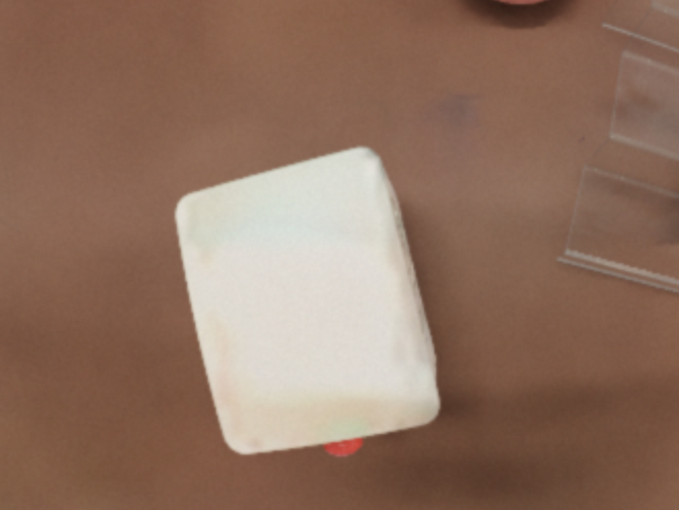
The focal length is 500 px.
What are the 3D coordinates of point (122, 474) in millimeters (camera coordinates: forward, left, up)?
(479, 243, -243)

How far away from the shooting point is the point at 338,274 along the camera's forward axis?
0.938ft

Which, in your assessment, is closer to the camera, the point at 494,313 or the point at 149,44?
the point at 494,313

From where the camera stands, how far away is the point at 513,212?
0.417 meters

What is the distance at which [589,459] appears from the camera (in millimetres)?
393

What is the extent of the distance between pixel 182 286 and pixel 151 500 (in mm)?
241

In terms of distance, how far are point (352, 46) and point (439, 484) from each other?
0.423 meters

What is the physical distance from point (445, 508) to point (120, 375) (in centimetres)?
34.9

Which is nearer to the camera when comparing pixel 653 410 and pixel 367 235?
pixel 367 235

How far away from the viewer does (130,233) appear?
19.14 inches

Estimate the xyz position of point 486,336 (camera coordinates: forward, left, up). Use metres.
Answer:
(0.417, -0.127, -0.073)

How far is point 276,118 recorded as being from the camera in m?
0.462

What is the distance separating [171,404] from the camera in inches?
18.49

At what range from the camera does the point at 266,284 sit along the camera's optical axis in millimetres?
294

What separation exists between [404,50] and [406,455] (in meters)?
0.379

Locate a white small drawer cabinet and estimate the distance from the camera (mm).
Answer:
[322, 362], 286 mm

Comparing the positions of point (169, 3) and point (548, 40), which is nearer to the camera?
point (548, 40)

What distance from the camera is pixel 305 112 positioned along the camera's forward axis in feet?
1.498
